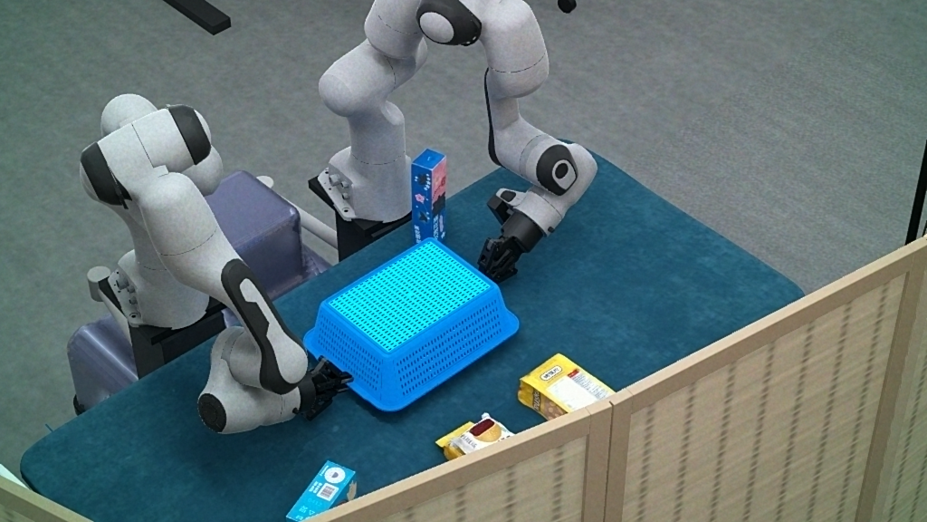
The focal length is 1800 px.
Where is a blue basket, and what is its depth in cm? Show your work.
Location: (425, 256)
Edges: (371, 271), (443, 381)
Span in pixels = √((443 − 371)² + (381 − 271)²) = 131 px
True span ≈ 25.2 cm
Depth = focal length × true span / span in pixels = 1800 × 25.2 / 131 = 346.3 cm
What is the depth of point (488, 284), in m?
3.363
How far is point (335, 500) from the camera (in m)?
2.947
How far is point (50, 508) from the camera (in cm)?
196.5
